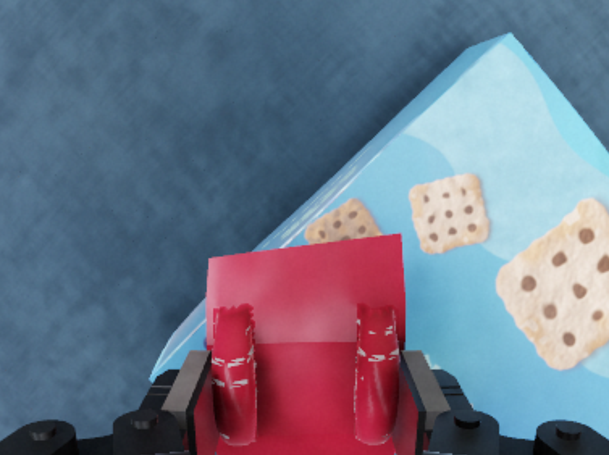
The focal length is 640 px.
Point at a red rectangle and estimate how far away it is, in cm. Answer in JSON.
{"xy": [309, 428], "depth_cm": 16.1}
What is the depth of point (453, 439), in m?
0.107
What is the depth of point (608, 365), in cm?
20.2
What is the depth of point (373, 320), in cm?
14.8
